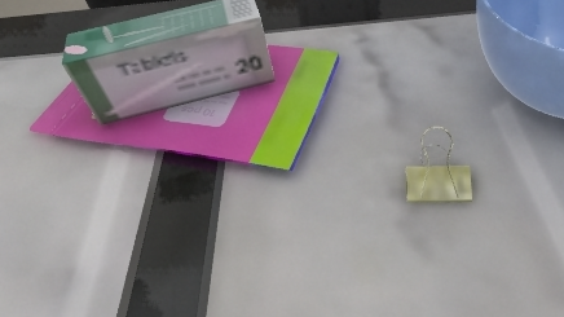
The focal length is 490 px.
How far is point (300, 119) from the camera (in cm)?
34.1
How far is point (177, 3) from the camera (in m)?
0.471
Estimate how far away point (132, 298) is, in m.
0.271
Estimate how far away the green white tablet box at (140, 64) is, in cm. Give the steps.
Real size ≈ 13.1 cm
Edges: (72, 82), (263, 34)
Apparent size = √((263 − 72)² + (82 − 34)²) = 197 px
Depth = focal length × real size ÷ apparent size = 490 × 13.1 ÷ 197 = 32.6 cm
